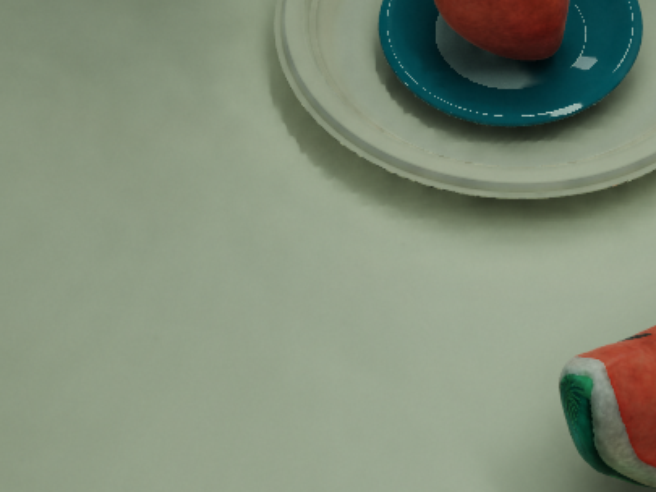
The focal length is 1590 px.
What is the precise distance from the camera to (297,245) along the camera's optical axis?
1.807ft

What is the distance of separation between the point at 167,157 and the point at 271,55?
0.062m

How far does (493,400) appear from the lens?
508 millimetres

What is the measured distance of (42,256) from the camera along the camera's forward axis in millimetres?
553

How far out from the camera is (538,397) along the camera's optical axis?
1.667 feet

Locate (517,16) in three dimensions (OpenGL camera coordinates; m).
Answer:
(0.067, 0.081, -0.559)

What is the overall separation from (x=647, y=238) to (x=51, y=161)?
214 mm

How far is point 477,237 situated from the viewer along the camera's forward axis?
1.803 ft

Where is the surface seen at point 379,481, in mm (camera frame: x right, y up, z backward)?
(16, -73, -492)

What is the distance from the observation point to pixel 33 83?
1.982ft

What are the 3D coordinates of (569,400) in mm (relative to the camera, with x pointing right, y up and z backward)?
(68, -44, -446)

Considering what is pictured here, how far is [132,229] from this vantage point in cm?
55.9

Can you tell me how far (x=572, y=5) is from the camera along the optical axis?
0.605 meters

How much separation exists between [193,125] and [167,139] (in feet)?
0.037

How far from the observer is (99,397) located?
0.516 meters
